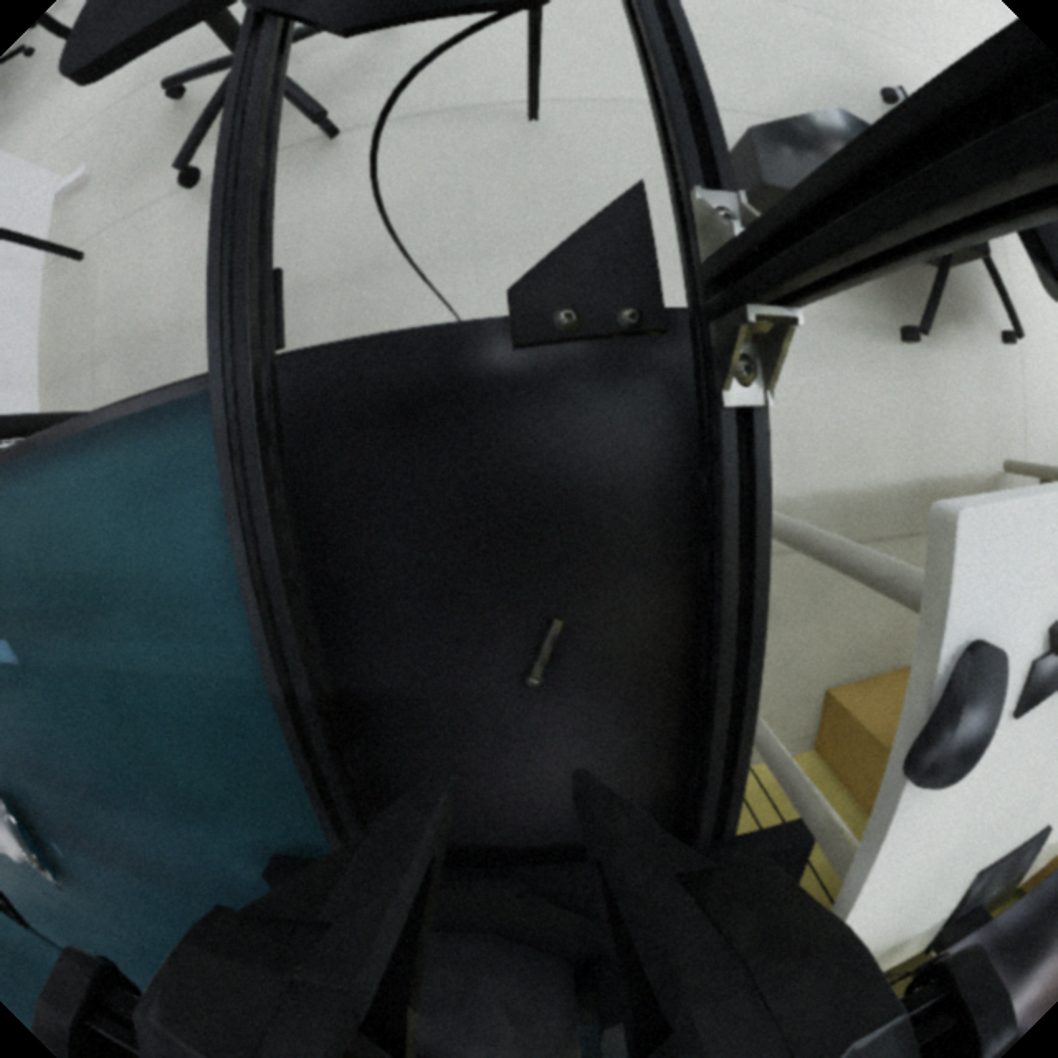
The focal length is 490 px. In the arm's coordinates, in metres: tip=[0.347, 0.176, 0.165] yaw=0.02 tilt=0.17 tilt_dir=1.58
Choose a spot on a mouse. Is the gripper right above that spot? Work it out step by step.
Mouse: pixel (971, 685)
Spot straight below the gripper: (519, 650)
Offset right in the image ≈ 0.260 m
Offset up in the image ≈ -0.044 m
Image right, in the arm's axes = (cos(yaw), sin(yaw)) = (cos(0.02), sin(0.02)) = (1.000, 0.020)
Image up, in the arm's axes = (-sin(yaw), cos(yaw)) = (-0.020, 1.000)
Move = offset right × image right + offset up × image up = 0.260 × (1.000, 0.020) + (-0.044) × (-0.020, 1.000) = (0.261, -0.039) m
Target = tip + move = (0.347, 0.176) + (0.261, -0.039) = (0.608, 0.137) m
Length of the move = √(0.261² + (-0.039)²) = 0.264 m
Lined up (within 0.02 m)? 0.264 ≥ 0.02, so no
